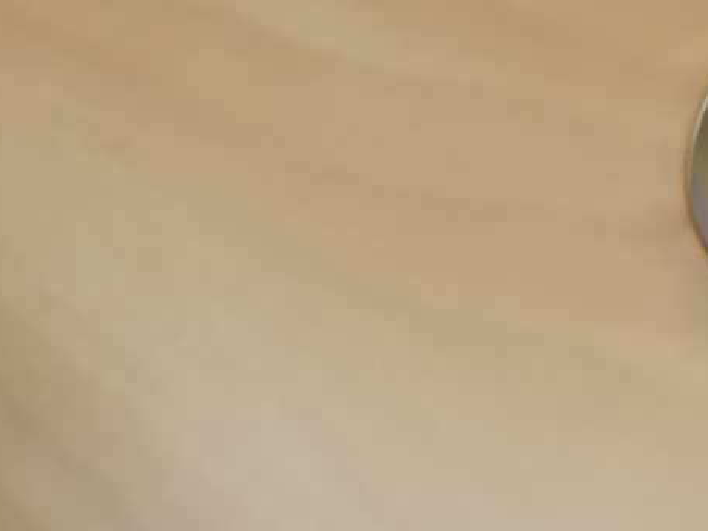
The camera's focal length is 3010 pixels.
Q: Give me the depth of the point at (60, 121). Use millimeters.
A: 344mm
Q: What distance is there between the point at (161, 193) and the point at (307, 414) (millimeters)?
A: 42mm
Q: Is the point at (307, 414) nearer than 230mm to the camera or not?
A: No
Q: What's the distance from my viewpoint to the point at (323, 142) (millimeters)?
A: 319mm
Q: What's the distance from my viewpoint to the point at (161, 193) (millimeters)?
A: 327mm
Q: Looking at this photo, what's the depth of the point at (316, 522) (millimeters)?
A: 285mm
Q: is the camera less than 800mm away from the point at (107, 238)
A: Yes
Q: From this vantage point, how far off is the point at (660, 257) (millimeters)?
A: 285mm
